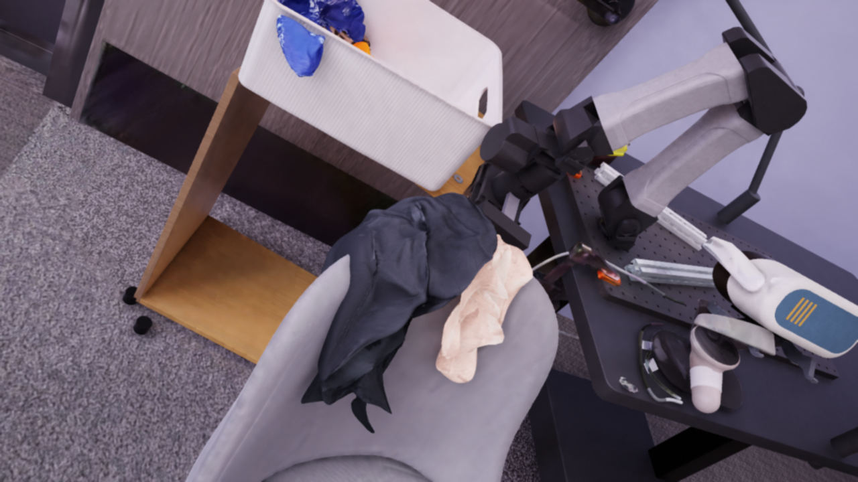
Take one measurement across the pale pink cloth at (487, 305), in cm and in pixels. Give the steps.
True size: about 18.8 cm
Edge pixels: (447, 377), (520, 250)
Size in the image = sqrt((520 - 447)^2 + (377 - 250)^2) = 146 px
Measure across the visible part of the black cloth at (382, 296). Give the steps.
True size: about 28.2 cm
Edge pixels: (315, 401), (451, 192)
Size in the image = sqrt((451 - 315)^2 + (401 - 192)^2) = 249 px
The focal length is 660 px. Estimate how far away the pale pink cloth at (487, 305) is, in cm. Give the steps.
Distance from the camera = focal length * true size / size in the image = 660 * 18.8 / 146 = 85.0 cm
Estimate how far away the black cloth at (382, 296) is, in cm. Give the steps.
Distance from the camera = focal length * true size / size in the image = 660 * 28.2 / 249 = 74.7 cm
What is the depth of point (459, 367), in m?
0.84
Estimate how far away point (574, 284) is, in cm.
95.8
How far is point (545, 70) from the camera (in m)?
1.43
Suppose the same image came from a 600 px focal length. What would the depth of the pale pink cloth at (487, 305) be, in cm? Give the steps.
Distance from the camera = focal length * true size / size in the image = 600 * 18.8 / 146 = 77.3 cm
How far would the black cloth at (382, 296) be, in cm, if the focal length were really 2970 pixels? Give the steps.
Distance from the camera = focal length * true size / size in the image = 2970 * 28.2 / 249 = 336.4 cm
